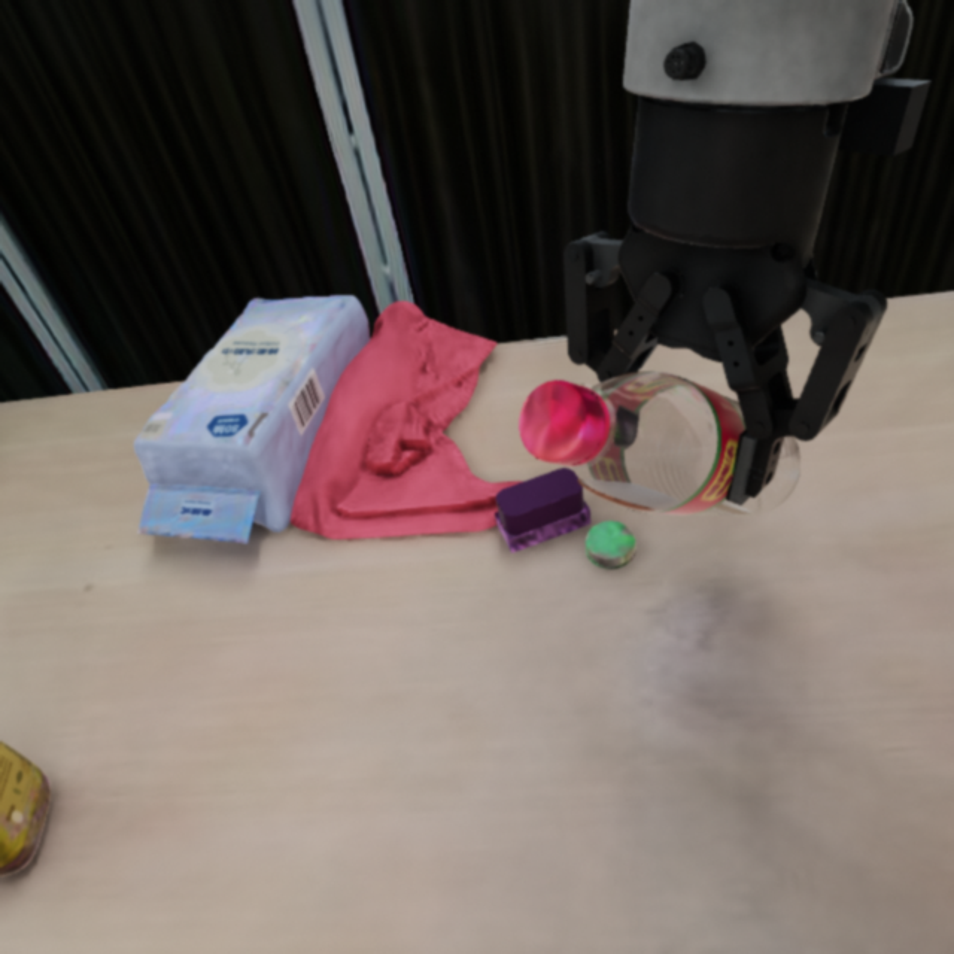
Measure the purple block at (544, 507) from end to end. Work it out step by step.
Actual size ≈ 6.6 cm
Endpoints: (497, 524), (582, 494)
Apparent size = sqrt((582 - 497)^2 + (524 - 494)^2) = 90 px
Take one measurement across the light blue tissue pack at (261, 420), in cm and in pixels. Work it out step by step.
Actual size ≈ 11.7 cm
Endpoints: (180, 386), (313, 443)
Apparent size = sqrt((313 - 180)^2 + (443 - 386)^2) = 145 px
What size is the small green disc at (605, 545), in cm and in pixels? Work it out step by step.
Actual size ≈ 3.4 cm
Endpoints: (586, 548), (634, 542)
Apparent size = sqrt((634 - 586)^2 + (548 - 542)^2) = 48 px
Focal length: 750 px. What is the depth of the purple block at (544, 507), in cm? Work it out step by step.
Depth = focal length * actual size / apparent size = 750 * 6.6 / 90 = 55.0 cm
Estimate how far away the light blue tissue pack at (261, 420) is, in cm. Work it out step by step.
Depth = focal length * actual size / apparent size = 750 * 11.7 / 145 = 60.5 cm
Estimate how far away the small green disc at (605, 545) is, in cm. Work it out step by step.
Depth = focal length * actual size / apparent size = 750 * 3.4 / 48 = 53.1 cm
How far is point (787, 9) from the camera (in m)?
0.228
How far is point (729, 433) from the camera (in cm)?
32.9
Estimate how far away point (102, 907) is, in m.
0.407
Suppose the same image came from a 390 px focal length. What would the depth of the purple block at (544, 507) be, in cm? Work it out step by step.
Depth = focal length * actual size / apparent size = 390 * 6.6 / 90 = 28.6 cm
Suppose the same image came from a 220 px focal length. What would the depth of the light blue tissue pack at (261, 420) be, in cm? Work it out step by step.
Depth = focal length * actual size / apparent size = 220 * 11.7 / 145 = 17.8 cm
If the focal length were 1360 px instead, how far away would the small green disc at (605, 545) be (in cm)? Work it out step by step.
Depth = focal length * actual size / apparent size = 1360 * 3.4 / 48 = 96.3 cm
